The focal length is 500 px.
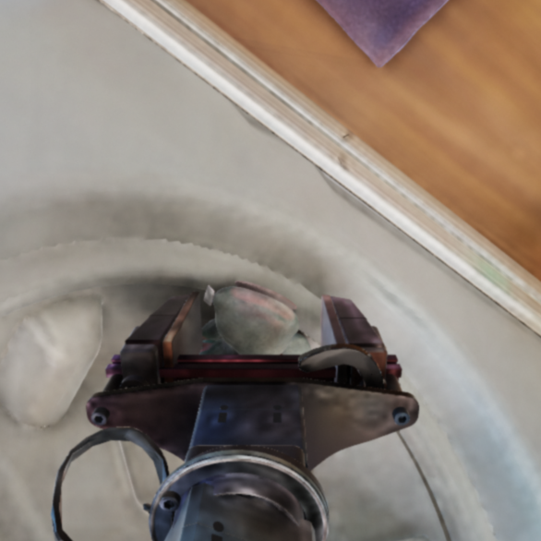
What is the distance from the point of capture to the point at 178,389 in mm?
151

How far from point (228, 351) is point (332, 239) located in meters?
0.068

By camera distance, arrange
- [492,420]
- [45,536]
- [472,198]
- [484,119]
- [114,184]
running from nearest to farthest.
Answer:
[114,184]
[45,536]
[492,420]
[484,119]
[472,198]

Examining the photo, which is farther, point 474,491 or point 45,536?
point 474,491

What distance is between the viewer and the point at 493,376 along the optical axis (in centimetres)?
22.8

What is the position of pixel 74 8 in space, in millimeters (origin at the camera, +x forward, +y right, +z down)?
(209, -81, -108)

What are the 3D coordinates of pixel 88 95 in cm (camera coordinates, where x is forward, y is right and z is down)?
(18.5, -6.6, -6.4)

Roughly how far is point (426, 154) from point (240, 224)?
120 mm

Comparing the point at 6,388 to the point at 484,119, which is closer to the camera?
the point at 6,388

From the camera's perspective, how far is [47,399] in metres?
0.200

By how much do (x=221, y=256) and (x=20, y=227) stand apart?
82 mm

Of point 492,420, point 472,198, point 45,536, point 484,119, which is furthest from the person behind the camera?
point 472,198

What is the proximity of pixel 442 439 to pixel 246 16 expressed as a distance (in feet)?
0.728

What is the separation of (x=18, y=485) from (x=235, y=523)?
0.462 feet

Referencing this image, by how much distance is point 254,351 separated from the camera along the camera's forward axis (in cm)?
21.4

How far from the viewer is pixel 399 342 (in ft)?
0.766

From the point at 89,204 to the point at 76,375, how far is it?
0.068m

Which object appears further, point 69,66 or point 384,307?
point 384,307

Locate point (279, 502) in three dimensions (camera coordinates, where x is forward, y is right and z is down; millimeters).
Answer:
(104, 2, 48)

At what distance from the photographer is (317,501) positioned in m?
0.108

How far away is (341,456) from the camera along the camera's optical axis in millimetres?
255

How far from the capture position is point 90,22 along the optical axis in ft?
0.689

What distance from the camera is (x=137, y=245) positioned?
0.196m
